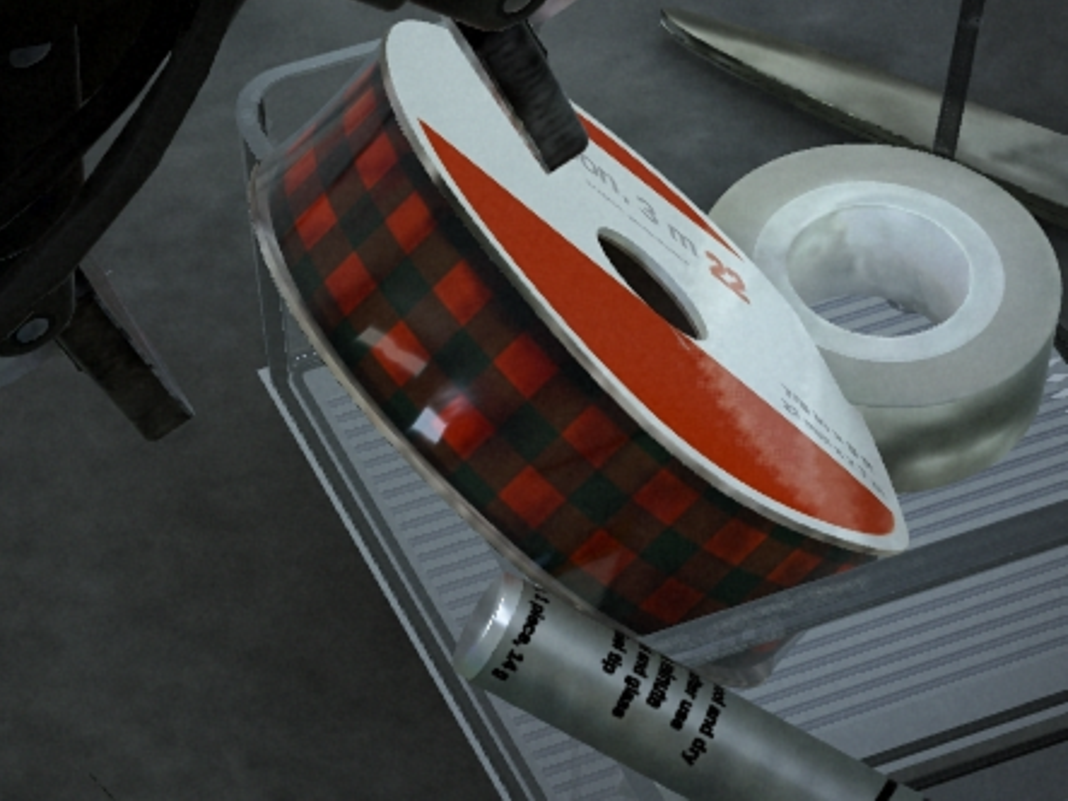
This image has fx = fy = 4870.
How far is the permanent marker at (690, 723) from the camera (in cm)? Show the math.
Real size ≈ 1.4 cm
Edges: (658, 783), (713, 682)
Apparent size = √((713 - 658)² + (783 - 682)²) = 115 px
Distance = focal length · real size / apparent size = 4870 · 1.4 / 115 = 59.3 cm
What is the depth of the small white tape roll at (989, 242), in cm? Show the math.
Real size ≈ 5.3 cm
Edges: (823, 147), (1021, 438)
Apparent size = √((1021 - 823)² + (438 - 147)²) = 352 px
Distance = focal length · real size / apparent size = 4870 · 5.3 / 352 = 73.3 cm
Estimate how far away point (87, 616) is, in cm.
68.6
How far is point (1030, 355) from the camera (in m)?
0.696
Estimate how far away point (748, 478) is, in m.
0.621
